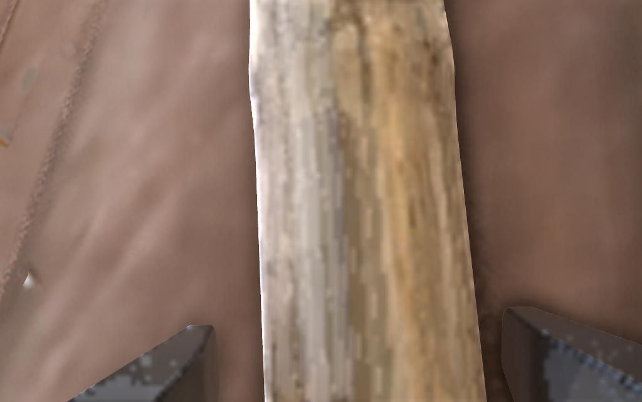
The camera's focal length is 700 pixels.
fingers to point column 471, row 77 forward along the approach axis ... 31 millimetres
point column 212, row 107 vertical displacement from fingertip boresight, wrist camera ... 32 millimetres up
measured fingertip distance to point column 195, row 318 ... 42 millimetres
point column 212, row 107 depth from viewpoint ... 149 millimetres
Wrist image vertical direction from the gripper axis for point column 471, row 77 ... up
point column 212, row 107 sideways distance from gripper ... 27 millimetres left
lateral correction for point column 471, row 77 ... right
